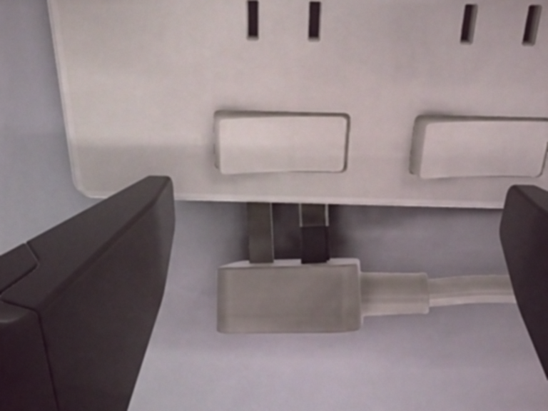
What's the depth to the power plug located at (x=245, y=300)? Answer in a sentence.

The camera's distance to the power plug located at (x=245, y=300) comes out to 6 inches.

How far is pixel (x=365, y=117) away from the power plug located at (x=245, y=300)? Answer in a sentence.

The Euclidean distance from pixel (x=365, y=117) to the power plug located at (x=245, y=300) measures 2 inches.

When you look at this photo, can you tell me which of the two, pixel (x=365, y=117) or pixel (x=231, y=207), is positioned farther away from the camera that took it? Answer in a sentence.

In this photo, of pixel (x=365, y=117) and pixel (x=231, y=207), the more distant one is pixel (x=231, y=207).

